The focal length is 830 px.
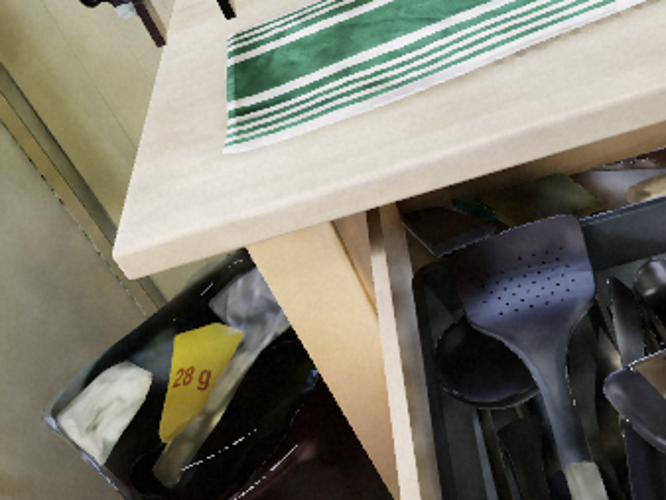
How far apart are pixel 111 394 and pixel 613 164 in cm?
59.0

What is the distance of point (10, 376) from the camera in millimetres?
1048

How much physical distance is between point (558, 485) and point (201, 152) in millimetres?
302

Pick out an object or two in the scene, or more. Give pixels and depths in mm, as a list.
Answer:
- green striped towel [493,6]: 550 mm

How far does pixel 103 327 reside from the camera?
1.305m

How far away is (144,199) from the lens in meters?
0.544

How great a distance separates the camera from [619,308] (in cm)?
53.1

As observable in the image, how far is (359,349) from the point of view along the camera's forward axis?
2.035 feet

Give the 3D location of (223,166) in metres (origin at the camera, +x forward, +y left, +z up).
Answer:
(0.539, 0.071, 0.055)

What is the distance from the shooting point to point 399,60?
54.4 cm

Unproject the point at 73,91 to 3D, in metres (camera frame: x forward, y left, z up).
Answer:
(1.243, 0.394, 0.243)

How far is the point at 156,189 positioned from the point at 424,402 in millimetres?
221

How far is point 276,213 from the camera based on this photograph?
19.49 inches

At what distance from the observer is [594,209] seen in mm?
646
